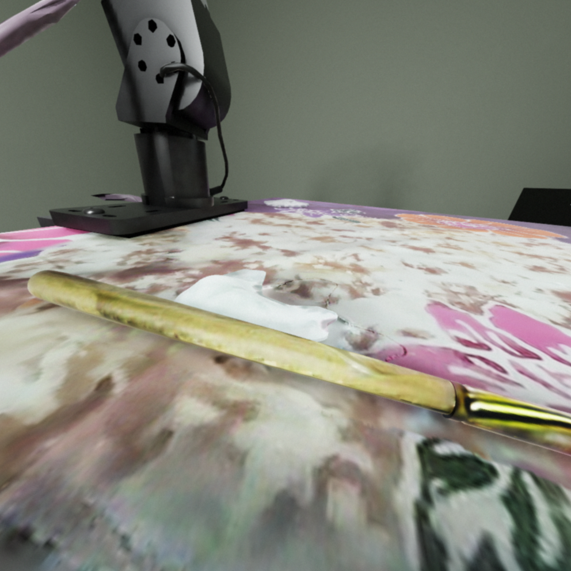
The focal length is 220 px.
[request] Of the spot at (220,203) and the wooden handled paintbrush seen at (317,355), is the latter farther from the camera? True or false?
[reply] False
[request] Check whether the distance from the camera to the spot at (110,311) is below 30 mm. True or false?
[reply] False
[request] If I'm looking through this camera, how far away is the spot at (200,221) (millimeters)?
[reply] 225 mm
